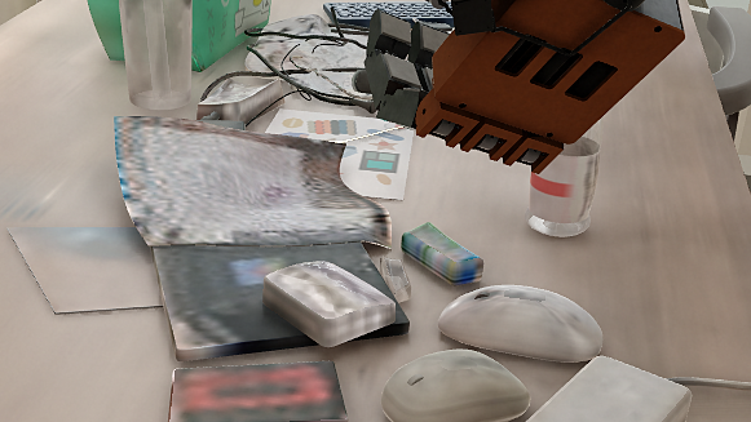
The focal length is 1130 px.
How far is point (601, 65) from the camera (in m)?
0.750
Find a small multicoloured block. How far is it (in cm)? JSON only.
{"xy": [465, 262], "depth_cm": 97.7}
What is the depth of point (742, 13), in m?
1.930
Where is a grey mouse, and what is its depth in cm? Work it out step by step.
Pixel: (449, 407)
Edges: (382, 409), (514, 376)
Size in pixels = √((514 - 382)² + (409 - 376)²) = 136 px
Physical size ≈ 9.8 cm
Depth = focal length × physical size / size in pixels = 1130 × 9.8 / 136 = 81.4 cm
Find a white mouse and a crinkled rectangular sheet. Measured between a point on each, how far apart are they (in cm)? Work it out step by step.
White mouse: pixel (500, 328), depth ≈ 88.0 cm
Crinkled rectangular sheet: pixel (217, 208), depth ≈ 104.9 cm
Difference across the image ≈ 26.8 cm
Depth difference = 104.9 - 88.0 = 16.9 cm
Distance = √(difference across the image² + depth difference²) = √(26.8² + 16.9²) = 31.7 cm
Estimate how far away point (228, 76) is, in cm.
135.3
